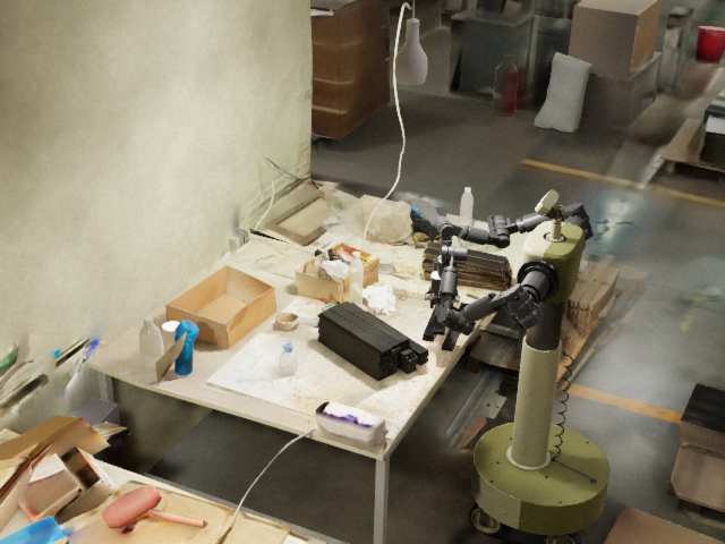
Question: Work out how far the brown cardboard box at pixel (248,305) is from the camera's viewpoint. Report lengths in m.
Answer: 4.53 m.

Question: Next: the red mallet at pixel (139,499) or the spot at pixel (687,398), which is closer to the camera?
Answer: The red mallet at pixel (139,499).

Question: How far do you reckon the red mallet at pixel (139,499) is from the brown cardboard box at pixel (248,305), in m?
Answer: 1.22 m.

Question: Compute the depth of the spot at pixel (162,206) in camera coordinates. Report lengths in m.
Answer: 4.62 m.

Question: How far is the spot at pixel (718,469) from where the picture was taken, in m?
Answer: 4.96 m.

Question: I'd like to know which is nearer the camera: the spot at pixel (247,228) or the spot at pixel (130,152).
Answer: The spot at pixel (130,152).

